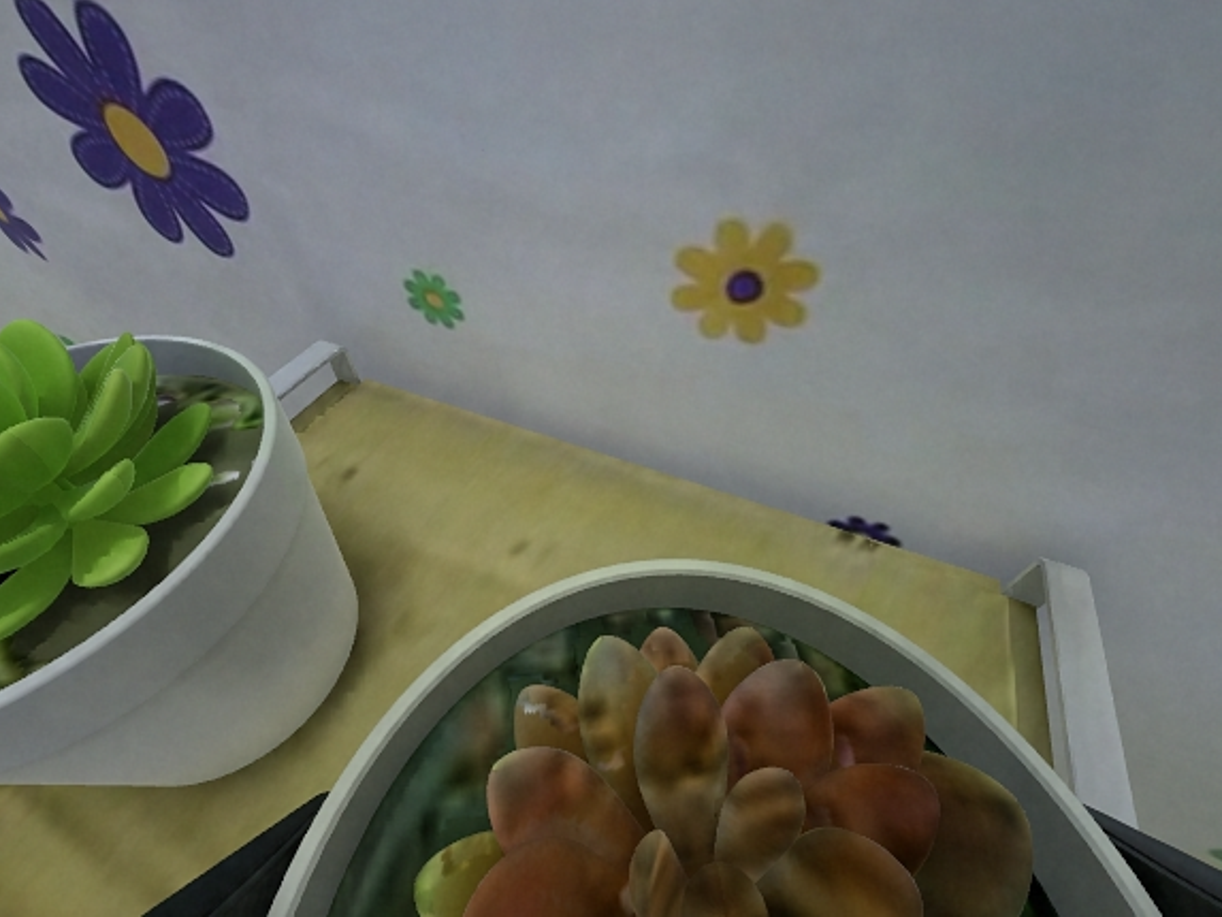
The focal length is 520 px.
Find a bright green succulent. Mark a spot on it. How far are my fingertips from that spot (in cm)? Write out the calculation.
Where the fingertips would meet: at (686, 842), depth ~ 6.9 cm
Bright green succulent: at (188, 578), depth ~ 8.8 cm
Ahead = object depth - fingertip depth = 8.8 - 6.9 = 1.9 cm
Right of the fingertips ~ -8.1 cm
Down from the fingertips ~ -2.9 cm
Total distance = sqrt(ahead**2 + right**2 + down**2) = sqrt(1.9**2 + (-8.1)**2 + (-2.9)**2) = 8.8 cm
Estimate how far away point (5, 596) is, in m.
0.092
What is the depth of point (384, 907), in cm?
6.3
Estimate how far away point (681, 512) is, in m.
0.202
